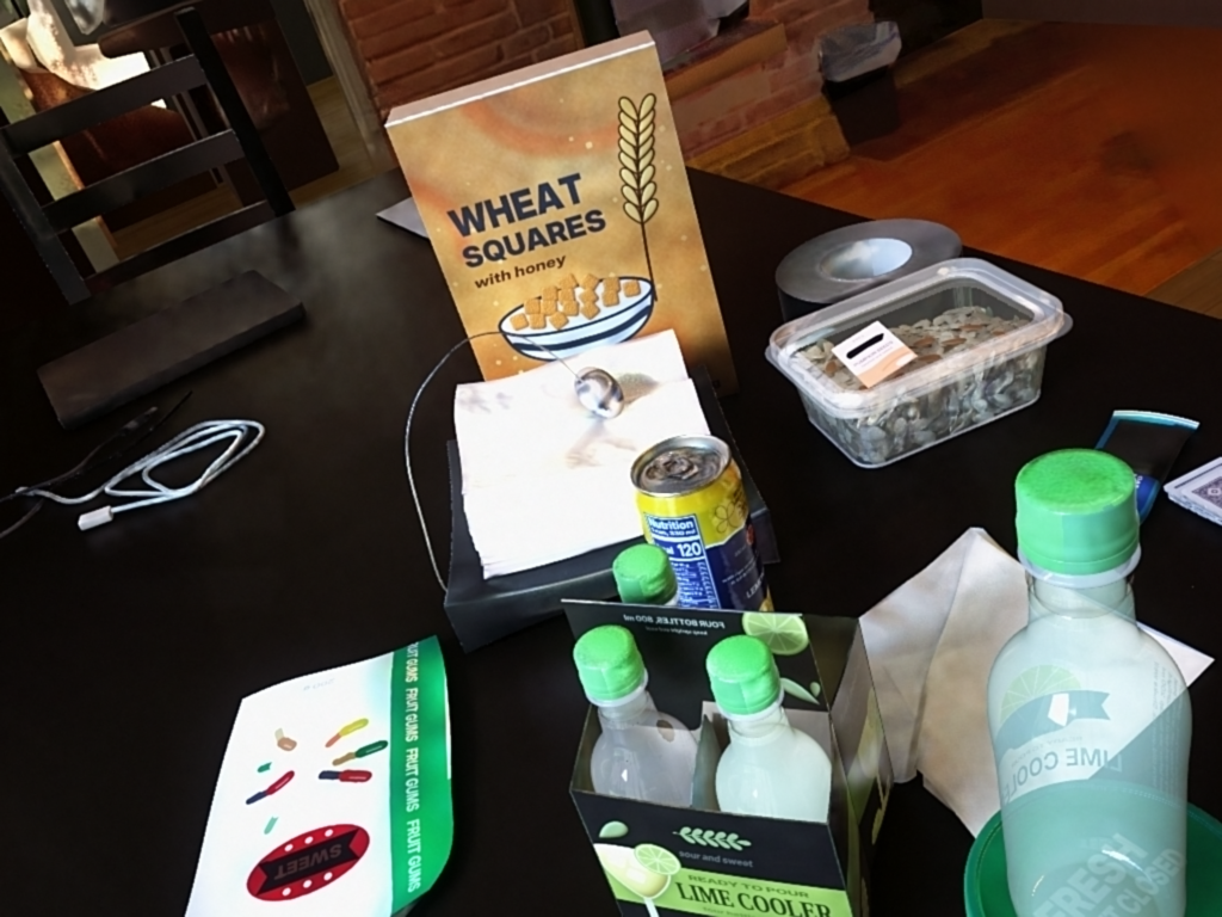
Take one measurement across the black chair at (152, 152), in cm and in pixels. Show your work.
True span ≈ 40.3 cm
Endpoints: (19, 219), (244, 106)
Span in pixels = √((244 − 19)² + (219 − 106)²) = 252 px
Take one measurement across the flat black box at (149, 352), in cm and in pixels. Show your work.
True span ≈ 29.7 cm
Endpoints: (50, 401), (281, 288)
Span in pixels = √((281 − 50)² + (401 − 288)²) = 257 px
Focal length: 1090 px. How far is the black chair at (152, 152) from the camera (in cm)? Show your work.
Depth = focal length × true span / span in pixels = 1090 × 40.3 / 252 = 174.3 cm
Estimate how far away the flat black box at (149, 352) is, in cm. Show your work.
Depth = focal length × true span / span in pixels = 1090 × 29.7 / 257 = 126.0 cm
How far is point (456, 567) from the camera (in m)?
0.73
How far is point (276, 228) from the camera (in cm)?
166.4
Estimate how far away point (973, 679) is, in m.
0.57
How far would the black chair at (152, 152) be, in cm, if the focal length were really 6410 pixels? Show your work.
Depth = focal length × true span / span in pixels = 6410 × 40.3 / 252 = 1025.1 cm
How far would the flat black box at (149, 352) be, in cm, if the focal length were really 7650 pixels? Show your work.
Depth = focal length × true span / span in pixels = 7650 × 29.7 / 257 = 884.1 cm
